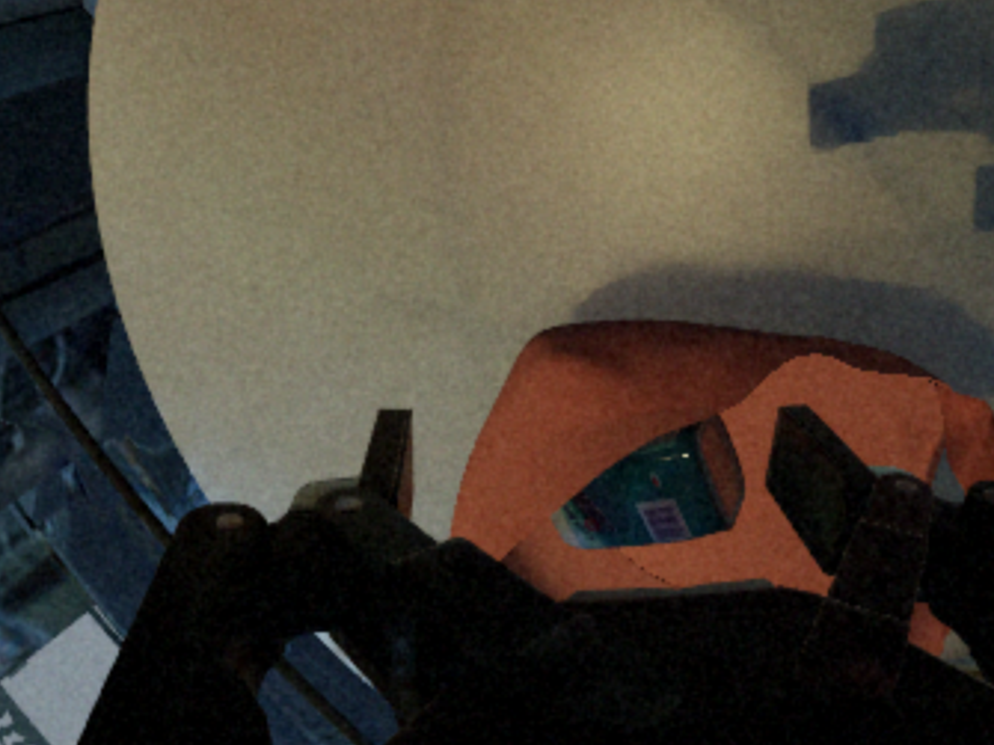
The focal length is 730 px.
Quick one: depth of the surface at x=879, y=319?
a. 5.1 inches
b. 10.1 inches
b

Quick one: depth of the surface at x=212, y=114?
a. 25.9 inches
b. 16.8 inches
b

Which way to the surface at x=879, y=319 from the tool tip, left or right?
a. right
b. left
a

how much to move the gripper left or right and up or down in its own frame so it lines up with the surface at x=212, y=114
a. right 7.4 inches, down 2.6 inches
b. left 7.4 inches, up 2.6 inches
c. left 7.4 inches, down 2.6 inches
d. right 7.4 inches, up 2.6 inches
b

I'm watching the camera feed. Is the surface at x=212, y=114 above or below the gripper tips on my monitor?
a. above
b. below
a

